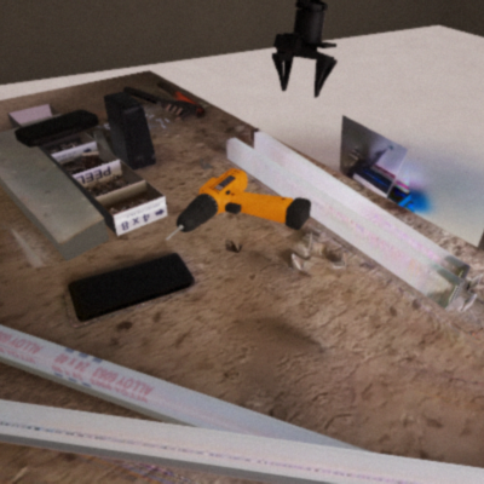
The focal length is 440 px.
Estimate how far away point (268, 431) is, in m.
0.43
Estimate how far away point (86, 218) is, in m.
0.72
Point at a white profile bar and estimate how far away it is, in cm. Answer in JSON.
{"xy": [407, 269], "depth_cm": 65.6}
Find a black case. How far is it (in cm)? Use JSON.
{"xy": [86, 119], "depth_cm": 98.4}
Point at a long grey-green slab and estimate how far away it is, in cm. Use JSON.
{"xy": [50, 201], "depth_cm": 76.3}
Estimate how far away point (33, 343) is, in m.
0.51
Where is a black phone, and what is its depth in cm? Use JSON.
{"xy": [170, 272], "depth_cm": 66.6}
